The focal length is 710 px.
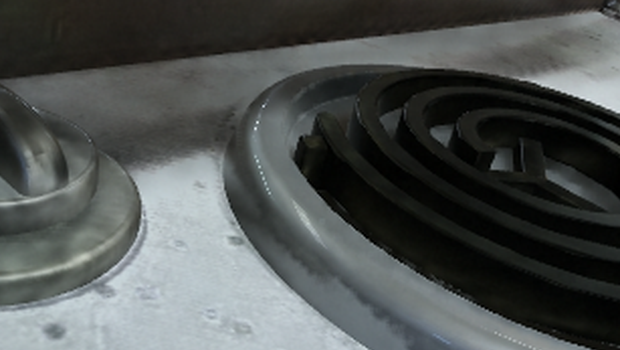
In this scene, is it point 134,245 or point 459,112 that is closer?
point 134,245

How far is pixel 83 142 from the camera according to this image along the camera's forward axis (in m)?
0.12

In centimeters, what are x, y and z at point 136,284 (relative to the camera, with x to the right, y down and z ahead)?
(-2.8, 1.8, 11.3)

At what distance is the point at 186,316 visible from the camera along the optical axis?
11.0 centimetres

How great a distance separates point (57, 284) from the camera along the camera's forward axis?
0.10 metres

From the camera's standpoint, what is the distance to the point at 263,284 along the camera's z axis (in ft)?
0.40

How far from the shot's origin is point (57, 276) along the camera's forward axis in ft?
0.34

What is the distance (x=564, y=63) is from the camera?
0.31m

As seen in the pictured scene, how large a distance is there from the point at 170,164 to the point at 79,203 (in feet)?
0.12

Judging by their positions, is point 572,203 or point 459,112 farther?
point 459,112

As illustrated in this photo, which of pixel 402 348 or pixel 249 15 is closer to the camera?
pixel 402 348

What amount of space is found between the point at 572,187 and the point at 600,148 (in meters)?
0.01

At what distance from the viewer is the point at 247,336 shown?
0.11m

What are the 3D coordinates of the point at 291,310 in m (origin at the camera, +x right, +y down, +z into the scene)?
(-0.003, 0.022, 0.118)

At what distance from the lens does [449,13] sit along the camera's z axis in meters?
0.31

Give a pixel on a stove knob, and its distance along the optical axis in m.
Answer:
(23,181), 0.105 m

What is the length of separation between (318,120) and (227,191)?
0.02 meters

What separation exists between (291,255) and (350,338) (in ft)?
0.06
